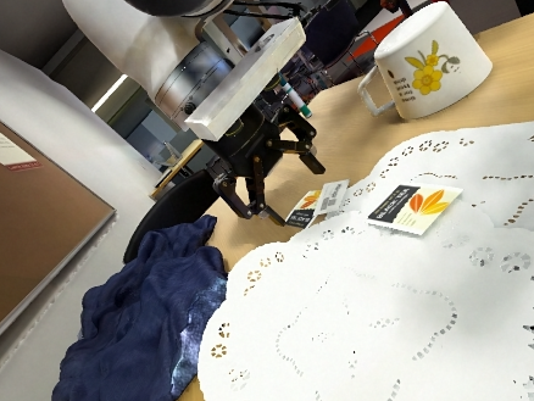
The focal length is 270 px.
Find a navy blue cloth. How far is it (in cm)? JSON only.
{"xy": [127, 313], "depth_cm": 48.5}
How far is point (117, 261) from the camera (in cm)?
122.1
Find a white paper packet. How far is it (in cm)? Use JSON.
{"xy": [338, 189], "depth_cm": 34.0}
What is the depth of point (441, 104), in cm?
30.1
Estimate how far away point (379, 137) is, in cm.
36.5
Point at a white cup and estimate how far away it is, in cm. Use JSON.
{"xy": [440, 68], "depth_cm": 28.4}
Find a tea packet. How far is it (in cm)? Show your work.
Location: (305, 216)
Edges: (294, 226), (321, 190)
Size in pixels = √((321 − 294)² + (226 − 190)²) = 45 px
Physical size ≈ 6.4 cm
Depth = focal length × physical size / size in pixels = 270 × 6.4 / 45 = 38.4 cm
